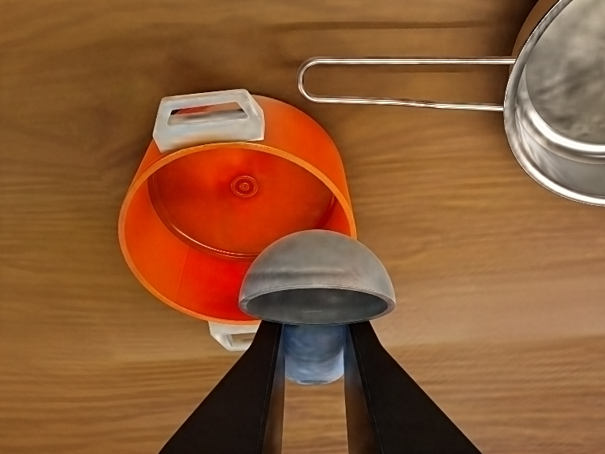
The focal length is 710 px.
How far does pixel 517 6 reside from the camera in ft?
0.790

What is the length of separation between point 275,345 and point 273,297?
0.039 feet

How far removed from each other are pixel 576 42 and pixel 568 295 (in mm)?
127

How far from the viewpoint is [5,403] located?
0.379 metres

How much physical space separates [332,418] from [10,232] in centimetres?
19.2

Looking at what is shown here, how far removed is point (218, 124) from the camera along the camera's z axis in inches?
8.84

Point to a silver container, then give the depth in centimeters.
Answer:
(547, 74), 25.5 centimeters

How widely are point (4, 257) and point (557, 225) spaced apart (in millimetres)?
240

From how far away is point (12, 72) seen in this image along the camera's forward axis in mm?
257

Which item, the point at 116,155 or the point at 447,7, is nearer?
the point at 447,7

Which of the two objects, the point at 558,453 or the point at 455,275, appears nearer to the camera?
the point at 455,275

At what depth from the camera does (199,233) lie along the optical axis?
298mm

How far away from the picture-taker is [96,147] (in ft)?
0.909

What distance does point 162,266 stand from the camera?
280mm

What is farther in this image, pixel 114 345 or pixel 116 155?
pixel 114 345

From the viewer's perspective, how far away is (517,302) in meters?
0.329

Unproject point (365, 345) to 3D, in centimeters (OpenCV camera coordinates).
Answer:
(1.5, 2.8, 16.9)

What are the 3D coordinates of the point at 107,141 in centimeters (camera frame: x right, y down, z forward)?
(-7.6, -3.3, 27.5)
